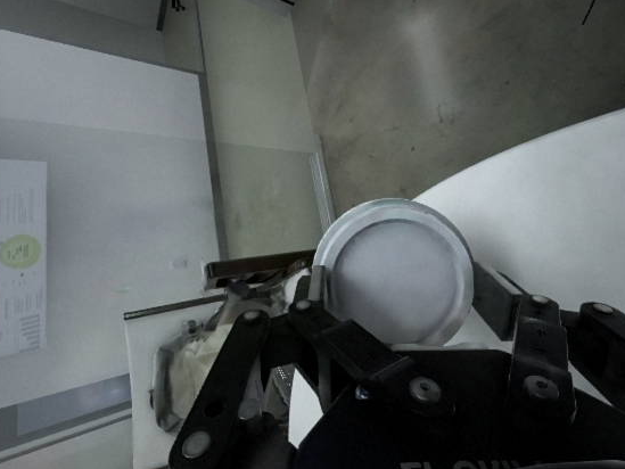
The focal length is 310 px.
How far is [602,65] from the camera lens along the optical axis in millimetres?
688

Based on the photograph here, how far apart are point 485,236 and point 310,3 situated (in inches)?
76.27

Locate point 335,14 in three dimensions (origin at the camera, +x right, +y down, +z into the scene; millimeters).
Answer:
(119, -1099, 1499)

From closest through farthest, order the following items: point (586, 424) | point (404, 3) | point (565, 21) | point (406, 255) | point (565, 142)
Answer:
point (586, 424) < point (406, 255) < point (565, 142) < point (565, 21) < point (404, 3)

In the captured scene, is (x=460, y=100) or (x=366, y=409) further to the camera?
(x=460, y=100)

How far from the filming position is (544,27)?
2.555 feet

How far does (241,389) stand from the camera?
0.270 ft

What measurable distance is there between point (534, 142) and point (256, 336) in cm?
20.8

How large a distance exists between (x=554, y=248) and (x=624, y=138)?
2.76 inches

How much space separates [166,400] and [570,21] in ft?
4.721

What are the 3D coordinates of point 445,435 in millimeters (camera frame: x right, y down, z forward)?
(28, 42, 65)

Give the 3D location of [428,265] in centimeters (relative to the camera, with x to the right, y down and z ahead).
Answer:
(6.0, 1.6, 15.5)

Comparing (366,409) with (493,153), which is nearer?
(366,409)

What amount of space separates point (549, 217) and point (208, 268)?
0.653 metres

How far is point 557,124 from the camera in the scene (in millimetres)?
773

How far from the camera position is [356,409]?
0.249ft

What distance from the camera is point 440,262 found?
0.154m

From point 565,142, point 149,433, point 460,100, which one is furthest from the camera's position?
point 460,100

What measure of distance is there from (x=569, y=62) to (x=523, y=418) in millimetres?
1032

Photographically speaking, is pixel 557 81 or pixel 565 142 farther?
pixel 557 81

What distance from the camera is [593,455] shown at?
0.201 ft

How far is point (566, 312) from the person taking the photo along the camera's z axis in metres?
0.113

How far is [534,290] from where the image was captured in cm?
19.9
